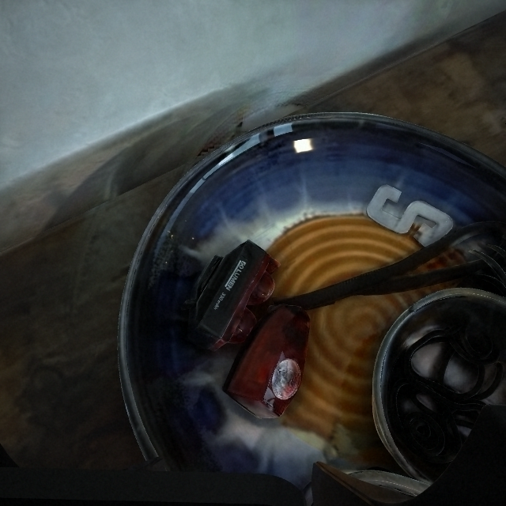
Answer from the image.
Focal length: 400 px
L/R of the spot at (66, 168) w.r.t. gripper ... left
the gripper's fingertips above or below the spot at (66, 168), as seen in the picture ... below
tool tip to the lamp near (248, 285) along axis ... 3.6 inches
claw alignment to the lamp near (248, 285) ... 0.1 inches to the right, 1.2 inches up
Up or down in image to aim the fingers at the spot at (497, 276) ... up
